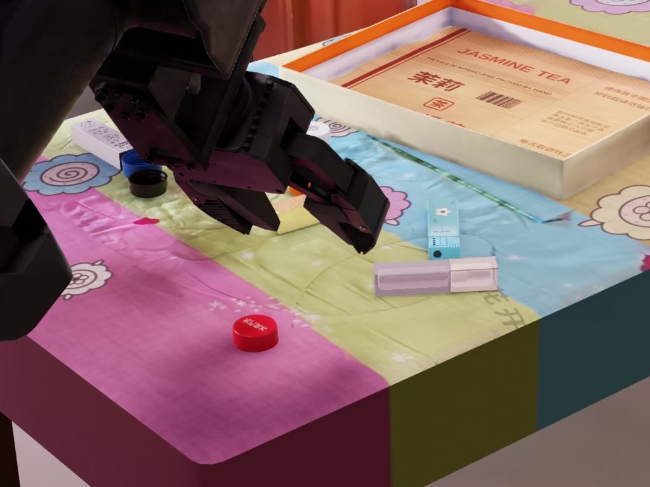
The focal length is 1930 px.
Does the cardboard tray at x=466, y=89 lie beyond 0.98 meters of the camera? Yep
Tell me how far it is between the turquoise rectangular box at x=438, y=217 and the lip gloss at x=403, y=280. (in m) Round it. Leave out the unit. 0.1
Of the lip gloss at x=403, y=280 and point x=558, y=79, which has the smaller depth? lip gloss at x=403, y=280
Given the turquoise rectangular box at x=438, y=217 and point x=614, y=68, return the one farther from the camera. point x=614, y=68
